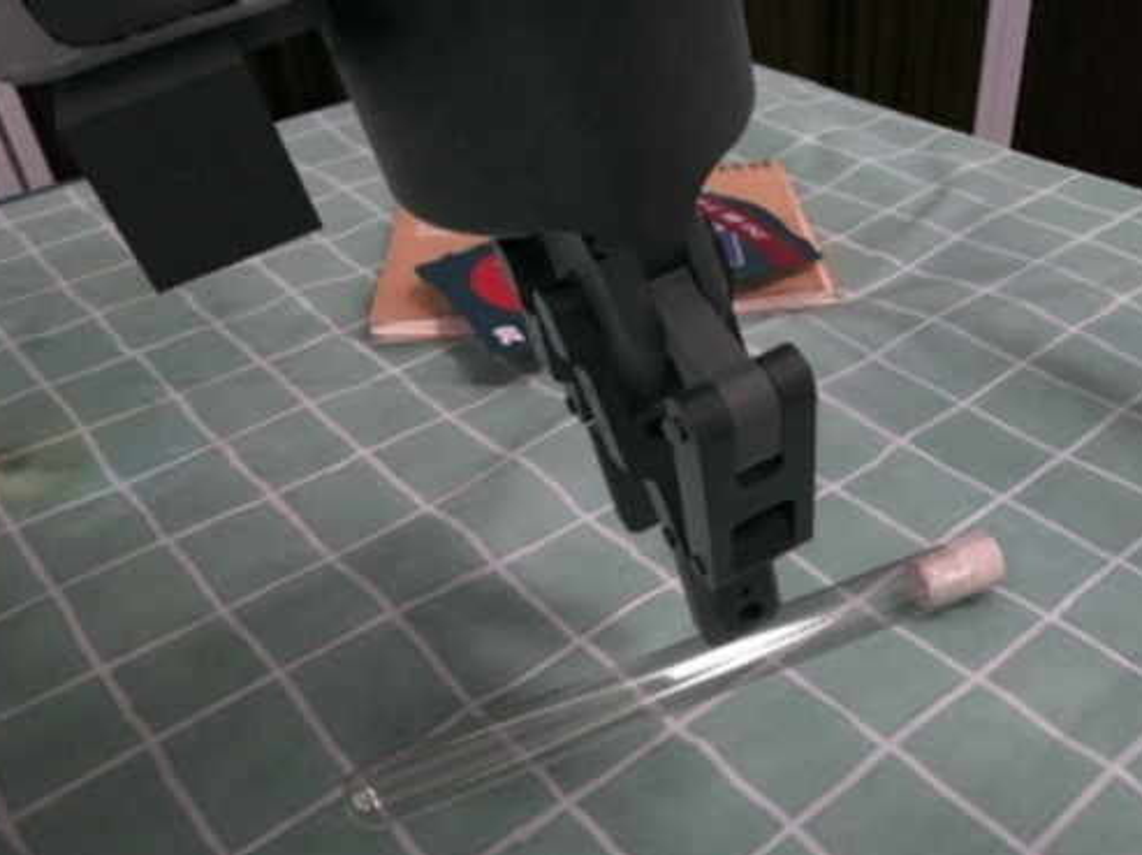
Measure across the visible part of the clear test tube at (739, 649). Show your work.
True span: about 19.5 cm
Edges: (345, 807), (961, 561)
Span in pixels = sqrt((961 - 345)^2 + (807 - 561)^2) = 663 px
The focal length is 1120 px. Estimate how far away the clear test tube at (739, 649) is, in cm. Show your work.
Distance from the camera = focal length * true span / span in pixels = 1120 * 19.5 / 663 = 32.9 cm
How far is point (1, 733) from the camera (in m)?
0.334
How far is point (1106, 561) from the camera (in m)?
0.384
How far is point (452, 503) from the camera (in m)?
0.416
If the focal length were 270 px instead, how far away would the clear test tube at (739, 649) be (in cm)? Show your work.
Distance from the camera = focal length * true span / span in pixels = 270 * 19.5 / 663 = 7.9 cm
